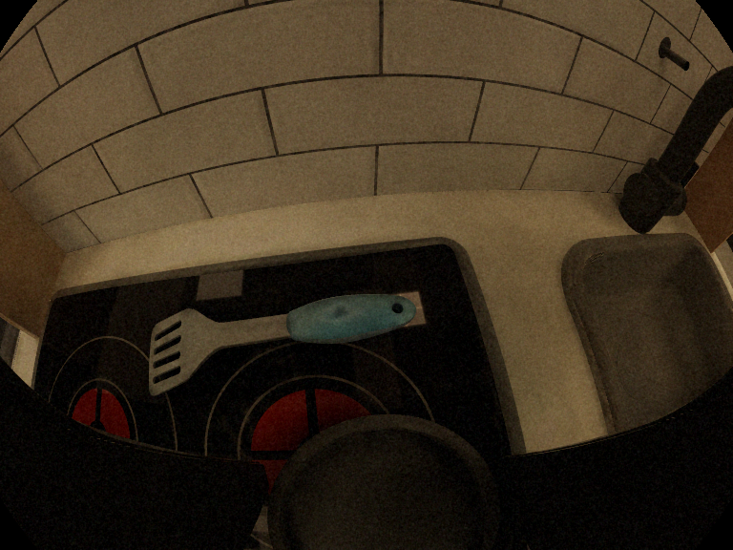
A string stretched from point <415, 156> to the spatula at <324, 322> would measure 3.8 inches.
Of point <436, 215> and point <578, 381>, the one farther from the camera is point <436, 215>.
The distance from the camera to the spatula at <324, 322> is 4.3 inches.
